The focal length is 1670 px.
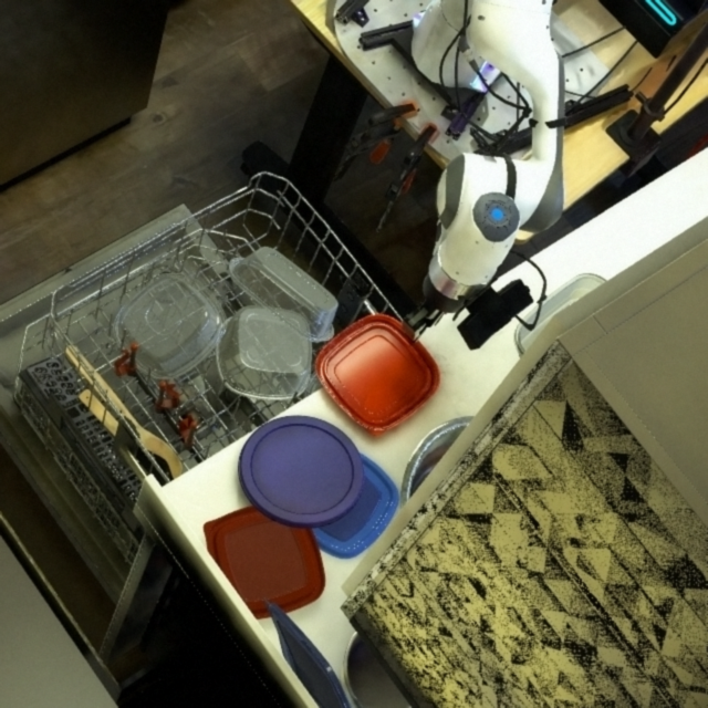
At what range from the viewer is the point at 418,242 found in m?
3.808

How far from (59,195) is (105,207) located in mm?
103

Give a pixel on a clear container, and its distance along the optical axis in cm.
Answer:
(260,358), 289.0 cm

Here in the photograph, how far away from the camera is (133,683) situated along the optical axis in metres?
3.149

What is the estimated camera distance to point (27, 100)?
3293 millimetres

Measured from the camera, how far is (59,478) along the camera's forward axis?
317.6 cm

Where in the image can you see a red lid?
[371,386]

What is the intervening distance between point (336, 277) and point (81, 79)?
28.76 inches

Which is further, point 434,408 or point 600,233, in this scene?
point 600,233

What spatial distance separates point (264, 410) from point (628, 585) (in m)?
2.039

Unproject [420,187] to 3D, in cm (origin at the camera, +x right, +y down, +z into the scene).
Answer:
(15.5, -38.5, 386.9)

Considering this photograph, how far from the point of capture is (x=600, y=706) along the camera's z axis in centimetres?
153.8

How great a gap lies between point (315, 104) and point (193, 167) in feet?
1.788

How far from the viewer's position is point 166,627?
2.938 meters

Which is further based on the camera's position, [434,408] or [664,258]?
[434,408]

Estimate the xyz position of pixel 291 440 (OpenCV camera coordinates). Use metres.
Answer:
(-0.094, 0.131, 2.520)

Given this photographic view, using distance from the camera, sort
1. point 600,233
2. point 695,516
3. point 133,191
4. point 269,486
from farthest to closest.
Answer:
point 133,191 → point 600,233 → point 269,486 → point 695,516

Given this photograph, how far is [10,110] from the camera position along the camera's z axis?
3282mm

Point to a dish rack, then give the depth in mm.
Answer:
(238, 414), 2992 mm

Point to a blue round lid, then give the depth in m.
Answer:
(300, 460), 2.503 m

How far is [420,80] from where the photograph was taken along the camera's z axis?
9.928 feet
